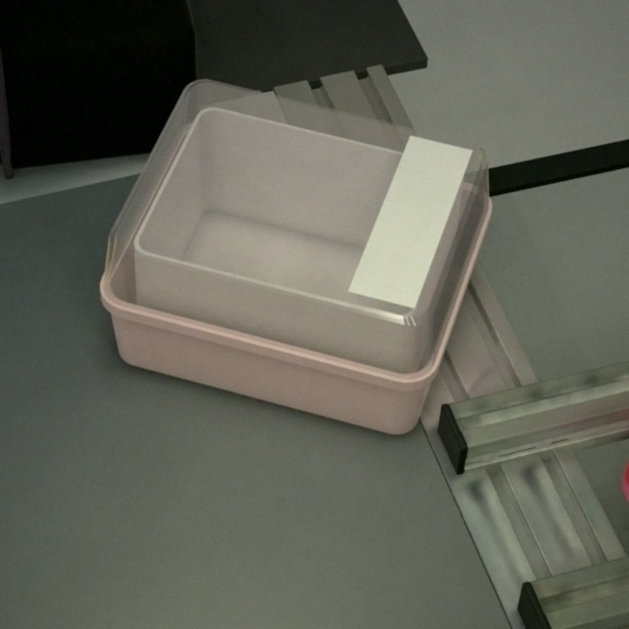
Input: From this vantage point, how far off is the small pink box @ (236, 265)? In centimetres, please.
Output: 96.1 cm.
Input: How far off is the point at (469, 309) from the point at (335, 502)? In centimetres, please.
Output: 15.8 cm.
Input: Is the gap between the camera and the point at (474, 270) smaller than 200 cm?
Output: Yes.
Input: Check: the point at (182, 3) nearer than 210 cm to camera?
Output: Yes.
